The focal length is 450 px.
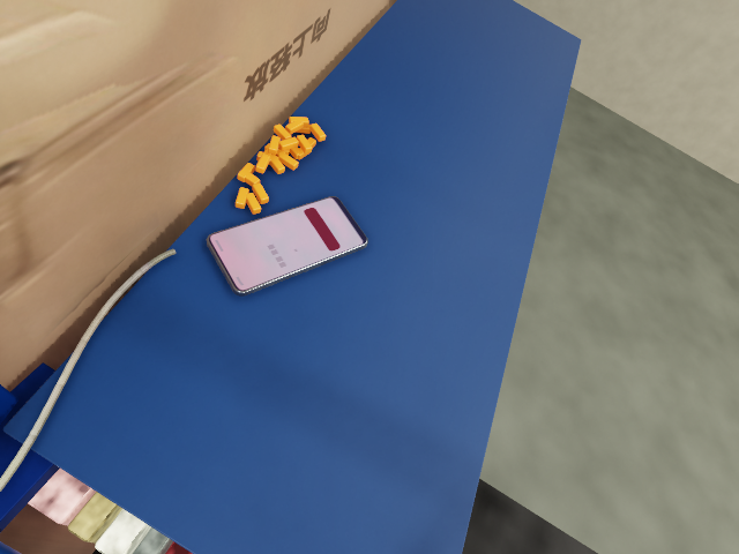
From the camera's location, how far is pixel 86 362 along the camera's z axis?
1.190 ft

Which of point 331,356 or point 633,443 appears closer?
point 331,356

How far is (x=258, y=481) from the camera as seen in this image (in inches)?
13.88

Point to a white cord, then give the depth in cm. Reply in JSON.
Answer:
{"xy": [12, 468], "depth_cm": 30.9}

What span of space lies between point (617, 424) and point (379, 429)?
1.273 m

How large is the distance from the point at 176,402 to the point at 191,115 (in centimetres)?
25.2

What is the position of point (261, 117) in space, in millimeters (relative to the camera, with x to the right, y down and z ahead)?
(-134, -198, 557)

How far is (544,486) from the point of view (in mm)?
1210

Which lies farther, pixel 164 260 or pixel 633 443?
pixel 633 443

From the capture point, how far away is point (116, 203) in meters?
0.370

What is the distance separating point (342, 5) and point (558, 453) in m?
1.230

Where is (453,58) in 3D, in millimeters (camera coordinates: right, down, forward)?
(143, -375, 772)

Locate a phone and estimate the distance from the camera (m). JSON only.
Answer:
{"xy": [254, 267], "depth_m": 0.441}

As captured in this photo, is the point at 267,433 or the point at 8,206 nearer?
the point at 8,206

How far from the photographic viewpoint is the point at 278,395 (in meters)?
0.392

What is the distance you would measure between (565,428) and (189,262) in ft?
4.090

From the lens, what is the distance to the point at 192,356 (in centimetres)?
38.9

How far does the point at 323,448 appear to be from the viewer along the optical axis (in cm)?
37.9

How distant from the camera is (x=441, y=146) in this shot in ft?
2.091
